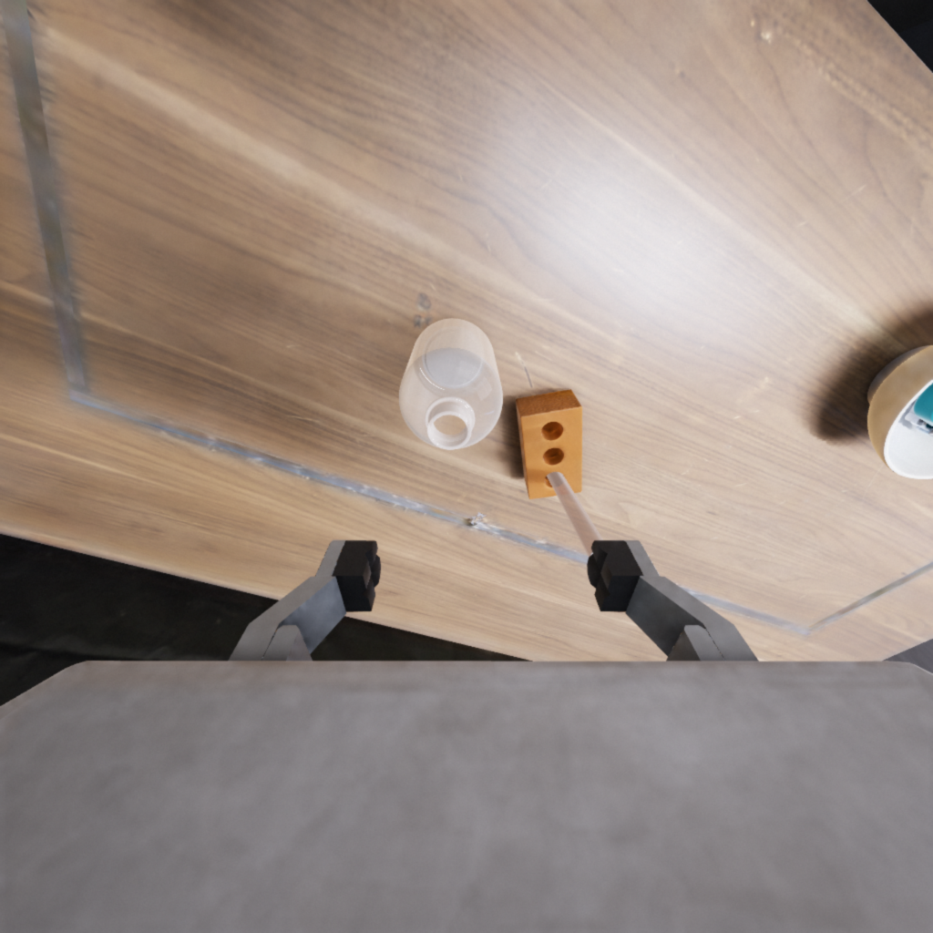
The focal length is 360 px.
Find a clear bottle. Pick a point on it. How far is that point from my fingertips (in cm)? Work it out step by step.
Where the fingertips would meet: at (484, 552), depth ≈ 12.8 cm
Clear bottle: at (446, 405), depth ≈ 21.4 cm
Ahead = object depth - fingertip depth = 21.4 - 12.8 = 8.6 cm
Right of the fingertips ≈ -1.8 cm
Down from the fingertips ≈ -6.7 cm
Straight-line distance = √(ahead² + right² + down²) = √(8.6² + (-1.8)² + (-6.7)²) = 11.0 cm
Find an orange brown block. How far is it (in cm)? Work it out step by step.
Location: (548, 430)
Opposite edges: (521, 447), (582, 440)
Apparent size = √((582 - 521)² + (447 - 440)²) = 61 px
Physical size ≈ 5.6 cm
Distance = focal length × physical size / apparent size = 360 × 5.6 / 61 = 33.0 cm
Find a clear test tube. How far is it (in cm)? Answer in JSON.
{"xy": [585, 535], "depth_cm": 26.8}
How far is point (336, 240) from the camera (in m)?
0.271
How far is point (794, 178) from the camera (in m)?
0.252
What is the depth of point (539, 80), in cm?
22.3
